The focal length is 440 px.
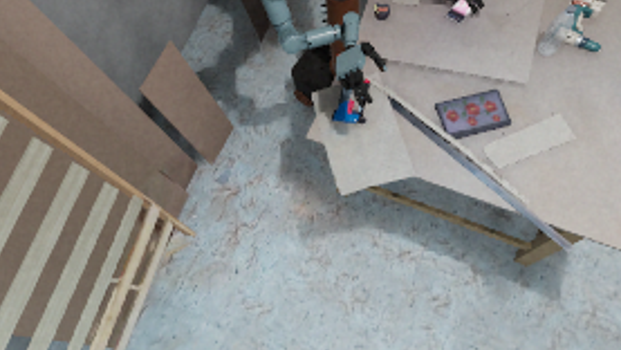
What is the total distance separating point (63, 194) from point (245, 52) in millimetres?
1737

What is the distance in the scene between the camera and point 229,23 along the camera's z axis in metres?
3.15

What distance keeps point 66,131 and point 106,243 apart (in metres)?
0.63

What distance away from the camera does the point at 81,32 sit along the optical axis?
2.22 metres

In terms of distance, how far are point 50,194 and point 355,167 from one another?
1265mm

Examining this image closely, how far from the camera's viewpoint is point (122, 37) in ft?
8.21

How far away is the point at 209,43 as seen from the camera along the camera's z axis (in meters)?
3.10

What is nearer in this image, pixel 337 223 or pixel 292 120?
pixel 337 223

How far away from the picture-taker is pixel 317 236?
2512 mm

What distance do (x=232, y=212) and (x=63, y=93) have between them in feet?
3.85

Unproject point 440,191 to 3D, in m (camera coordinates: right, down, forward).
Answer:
(0.723, 0.098, 2.534)

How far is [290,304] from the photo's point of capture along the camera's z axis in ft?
7.84

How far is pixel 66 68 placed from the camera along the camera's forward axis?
5.762ft

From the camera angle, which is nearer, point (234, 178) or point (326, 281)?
point (326, 281)

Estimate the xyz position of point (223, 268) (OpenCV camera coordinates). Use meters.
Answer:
(-0.510, 0.539, 2.501)

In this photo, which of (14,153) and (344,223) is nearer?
(14,153)

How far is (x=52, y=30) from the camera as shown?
166.7cm
